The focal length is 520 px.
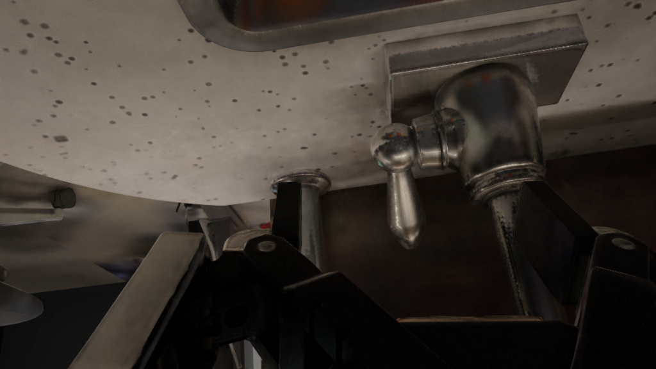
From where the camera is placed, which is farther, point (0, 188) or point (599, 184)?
point (0, 188)

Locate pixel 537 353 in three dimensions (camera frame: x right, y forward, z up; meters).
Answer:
(0.036, 0.089, -0.029)

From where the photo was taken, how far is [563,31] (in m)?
0.236

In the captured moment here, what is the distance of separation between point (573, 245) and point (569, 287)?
0.013 meters

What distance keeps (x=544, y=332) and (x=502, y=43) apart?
0.575 feet

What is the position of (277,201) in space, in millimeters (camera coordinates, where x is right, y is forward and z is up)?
(-14, 146, -5)

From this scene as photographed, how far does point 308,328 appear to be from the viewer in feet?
0.310

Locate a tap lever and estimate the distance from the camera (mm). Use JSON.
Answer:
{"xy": [391, 138], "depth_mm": 242}

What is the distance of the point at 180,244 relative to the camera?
0.111 m

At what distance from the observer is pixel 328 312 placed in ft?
0.292

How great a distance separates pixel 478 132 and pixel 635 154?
218 mm

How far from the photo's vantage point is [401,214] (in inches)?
10.41

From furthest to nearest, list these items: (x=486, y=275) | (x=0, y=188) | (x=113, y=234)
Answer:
(x=113, y=234) → (x=0, y=188) → (x=486, y=275)

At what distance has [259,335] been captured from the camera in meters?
0.122

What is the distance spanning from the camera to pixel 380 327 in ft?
0.282

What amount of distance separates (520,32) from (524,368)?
0.192m

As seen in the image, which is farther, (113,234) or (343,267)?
(113,234)

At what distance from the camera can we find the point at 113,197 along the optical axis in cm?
166.7
